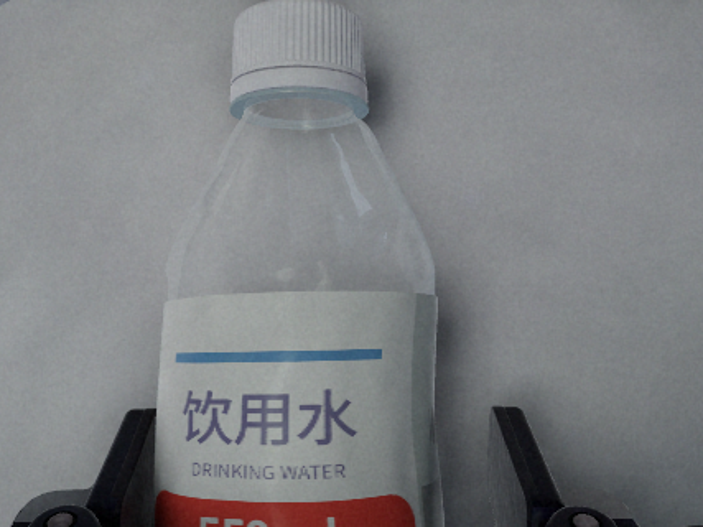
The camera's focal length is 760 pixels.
Which would the camera see as farther away: the clear plastic bottle @ (302, 270) or point (33, 198)?
point (33, 198)
Which is the far one, point (277, 43) or point (552, 107)?
point (552, 107)
Need depth of point (629, 78) from the camera. In mm, please.
211
So how far away from us is point (629, 112) in this picture, in mm?
211
